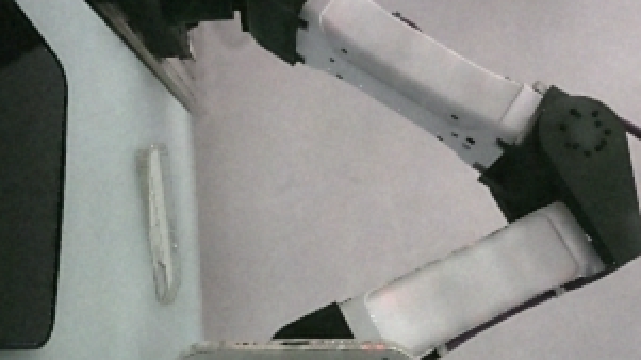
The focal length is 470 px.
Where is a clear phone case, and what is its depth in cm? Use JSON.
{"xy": [162, 182], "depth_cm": 48.8}
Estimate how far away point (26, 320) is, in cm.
21.2
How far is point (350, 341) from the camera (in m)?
0.13
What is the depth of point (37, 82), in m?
0.23
